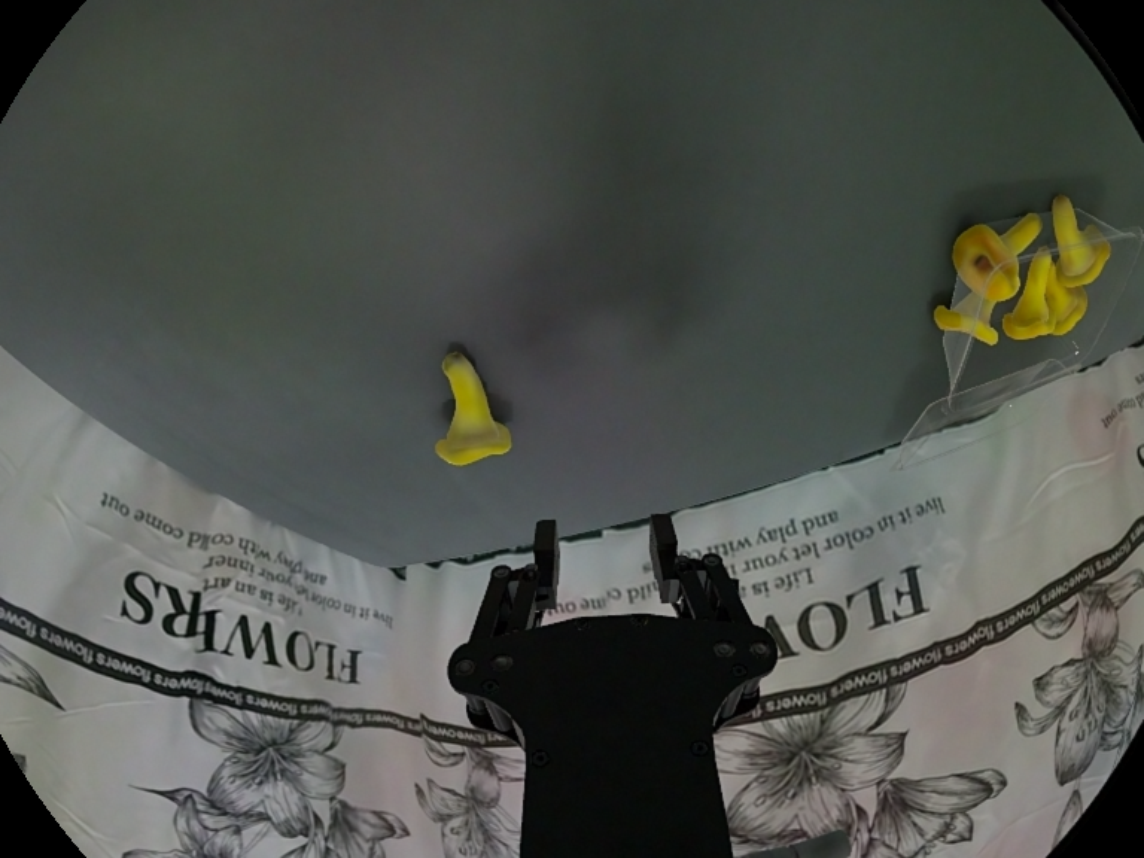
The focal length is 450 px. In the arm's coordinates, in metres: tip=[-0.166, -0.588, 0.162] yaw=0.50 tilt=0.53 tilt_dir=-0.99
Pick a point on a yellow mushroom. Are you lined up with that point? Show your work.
Yellow mushroom: pixel (468, 440)
Where the gripper would land: (584, 369)
Error right in the image ~ -0.060 m
Error up in the image ~ -0.014 m
Image right, in the arm's axes = (cos(yaw), sin(yaw)) = (cos(0.50), sin(0.50)) = (0.878, 0.479)
Image up, in the arm's axes = (-sin(yaw), cos(yaw)) = (-0.479, 0.878)
Move = error right * image right + error up * image up = -0.060 * (0.878, 0.479) + (-0.014) * (-0.479, 0.878) = (-0.046, -0.041) m
Target = tip + move = (-0.166, -0.588) + (-0.046, -0.041) = (-0.212, -0.629) m
Distance to move = sqrt((-0.046)**2 + (-0.041)**2) = 0.062 m
Lined up (within 0.02 m)? 0.062 >= 0.02, so no
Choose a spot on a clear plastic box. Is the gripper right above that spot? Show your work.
Clear plastic box: pixel (1000, 382)
Where the gripper would land: (584, 369)
Error right in the image ~ 0.260 m
Error up in the image ~ 0.012 m, after correcting for the viewing angle (in raw pixels, the point is below the landing spot)
Image right, in the arm's axes = (cos(yaw), sin(yaw)) = (cos(0.50), sin(0.50)) = (0.878, 0.479)
Image up, in the arm's axes = (-sin(yaw), cos(yaw)) = (-0.479, 0.878)
Move = error right * image right + error up * image up = 0.260 * (0.878, 0.479) + 0.012 * (-0.479, 0.878) = (0.223, 0.135) m
Target = tip + move = (-0.166, -0.588) + (0.223, 0.135) = (0.057, -0.453) m
Distance to move = sqrt(0.223**2 + 0.135**2) = 0.261 m
Lined up (within 0.02 m)? 0.261 >= 0.02, so no
